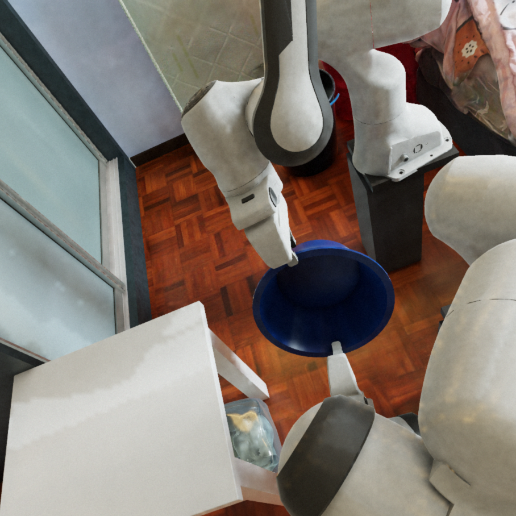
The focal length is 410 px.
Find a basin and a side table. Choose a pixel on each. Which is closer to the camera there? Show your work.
Basin: at (341, 279), depth ≈ 86.6 cm
Side table: at (126, 454), depth ≈ 67.0 cm
Compare the depths: 67.0 < 86.6
Closer: side table
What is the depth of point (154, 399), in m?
0.71
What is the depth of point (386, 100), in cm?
79.4
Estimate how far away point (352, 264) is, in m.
0.84
